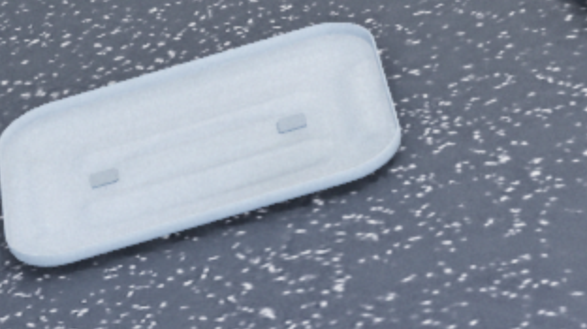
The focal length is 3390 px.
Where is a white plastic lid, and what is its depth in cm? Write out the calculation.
Position in the image: (74, 196)
Endpoints: (2, 199), (387, 87)
Size in pixels = √((387 − 2)² + (199 − 87)²) = 401 px
Actual size ≈ 28.5 cm
Depth = focal length × actual size / size in pixels = 3390 × 28.5 / 401 = 240.9 cm
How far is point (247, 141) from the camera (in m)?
2.395
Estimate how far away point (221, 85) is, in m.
2.471
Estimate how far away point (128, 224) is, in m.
2.353
